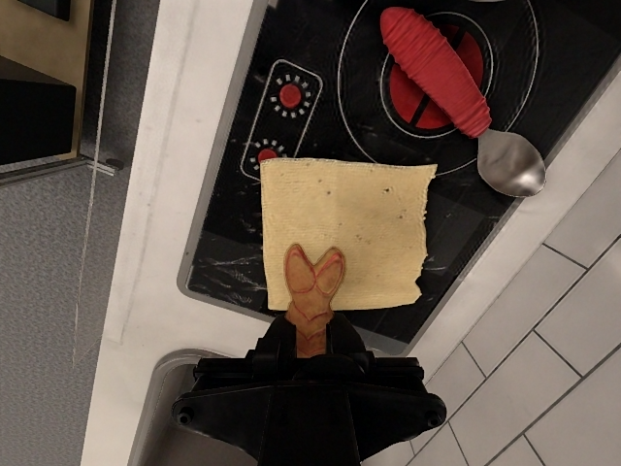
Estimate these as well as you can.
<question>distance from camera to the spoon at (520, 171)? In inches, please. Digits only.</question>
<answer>6.8</answer>
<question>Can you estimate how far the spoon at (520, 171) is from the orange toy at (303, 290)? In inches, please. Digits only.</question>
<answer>5.9</answer>
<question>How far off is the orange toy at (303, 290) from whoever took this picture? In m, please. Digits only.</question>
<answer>0.148</answer>
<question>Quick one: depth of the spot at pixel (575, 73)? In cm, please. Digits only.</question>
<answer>15.6</answer>
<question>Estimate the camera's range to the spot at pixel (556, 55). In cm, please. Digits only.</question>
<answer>15.2</answer>
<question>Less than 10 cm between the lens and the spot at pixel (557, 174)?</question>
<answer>nope</answer>
